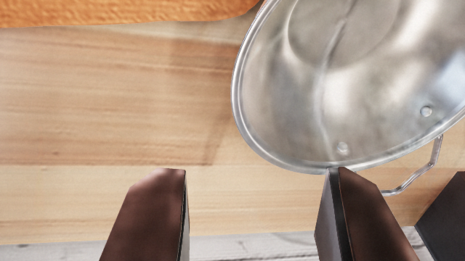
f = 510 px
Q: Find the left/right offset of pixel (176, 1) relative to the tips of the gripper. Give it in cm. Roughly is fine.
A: 2 left
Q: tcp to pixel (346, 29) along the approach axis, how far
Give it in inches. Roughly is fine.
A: 3
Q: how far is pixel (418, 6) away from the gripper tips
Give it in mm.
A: 102
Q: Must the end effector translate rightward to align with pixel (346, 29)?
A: yes
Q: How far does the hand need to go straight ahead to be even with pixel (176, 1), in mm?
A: 58
